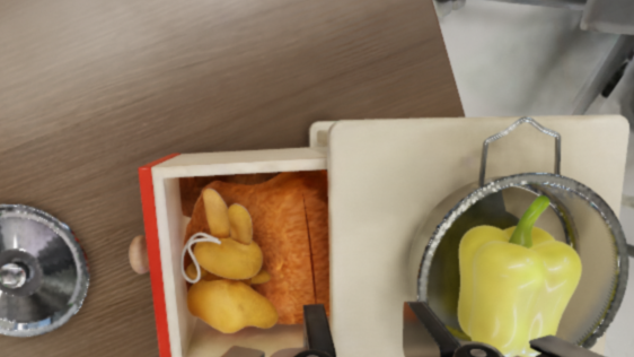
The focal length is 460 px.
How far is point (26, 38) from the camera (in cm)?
30.3
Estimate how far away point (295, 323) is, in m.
0.28
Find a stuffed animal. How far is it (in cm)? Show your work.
Pixel: (234, 273)
Edge pixels: (208, 188), (236, 331)
Apparent span = sqrt((236 - 208)^2 + (331 - 188)^2) = 146 px
Real span ≈ 8.0 cm
Depth = focal length * real span / apparent span = 460 * 8.0 / 146 = 25.2 cm
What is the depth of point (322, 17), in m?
0.32
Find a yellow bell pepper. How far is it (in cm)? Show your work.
Pixel: (518, 304)
Edge pixels: (458, 315), (578, 256)
Apparent span = sqrt((578 - 458)^2 + (315 - 256)^2) = 134 px
Real span ≈ 5.9 cm
Depth = focal length * real span / apparent span = 460 * 5.9 / 134 = 20.3 cm
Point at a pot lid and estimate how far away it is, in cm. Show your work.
Pixel: (12, 281)
Edge pixels: (16, 203), (16, 336)
Apparent span = 336 - 203 = 133 px
Real span ≈ 9.8 cm
Depth = focal length * real span / apparent span = 460 * 9.8 / 133 = 33.9 cm
